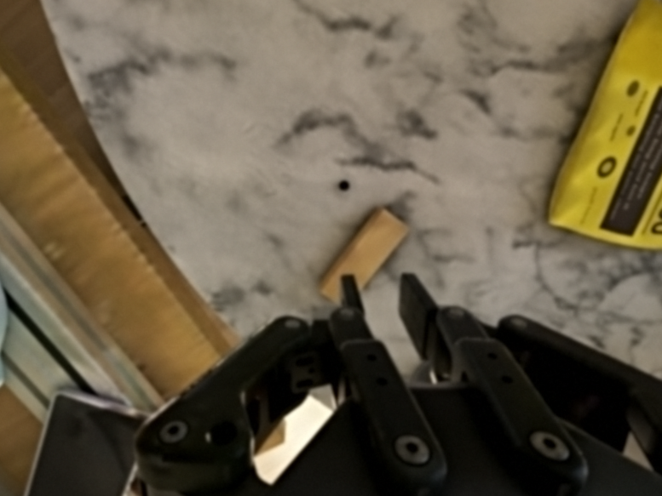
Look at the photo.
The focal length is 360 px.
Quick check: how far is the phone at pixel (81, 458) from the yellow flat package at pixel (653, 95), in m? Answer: Straight line: 0.507 meters.
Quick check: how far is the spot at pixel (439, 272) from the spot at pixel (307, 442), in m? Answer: Straight line: 0.223 meters.
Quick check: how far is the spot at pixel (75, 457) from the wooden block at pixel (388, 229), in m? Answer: Straight line: 0.324 meters.
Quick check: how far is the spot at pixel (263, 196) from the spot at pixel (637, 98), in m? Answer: Straight line: 0.253 meters.
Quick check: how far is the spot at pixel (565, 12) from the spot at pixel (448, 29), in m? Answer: Straight line: 0.076 meters.
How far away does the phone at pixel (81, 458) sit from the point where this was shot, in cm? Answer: The phone at pixel (81, 458) sits about 30.7 centimeters away.
